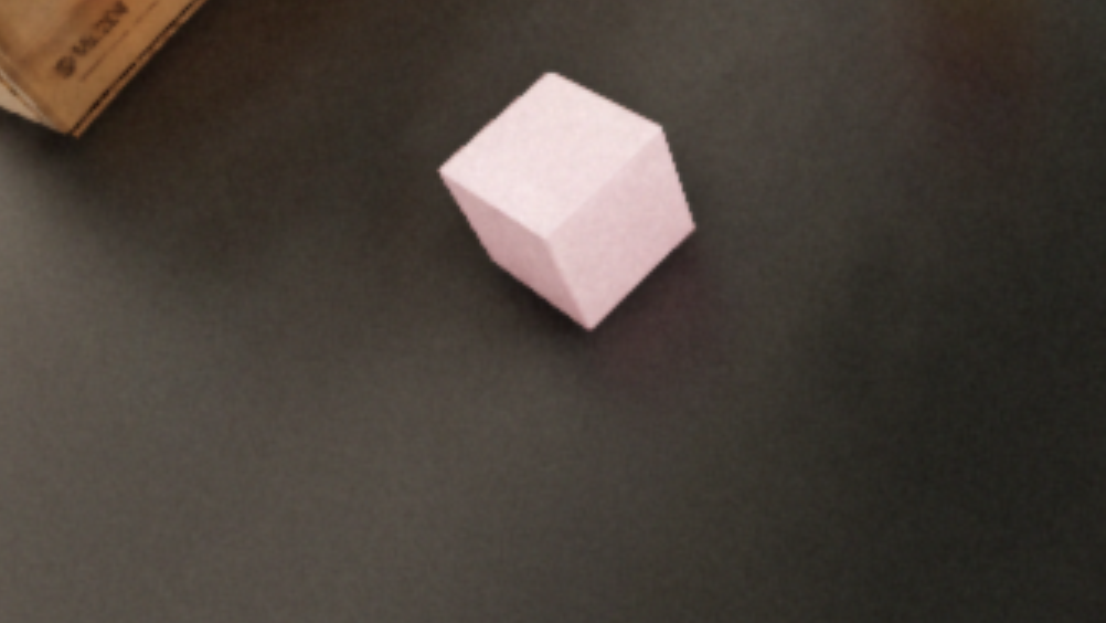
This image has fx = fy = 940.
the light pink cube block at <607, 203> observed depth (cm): 18.1
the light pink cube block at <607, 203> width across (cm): 4.6
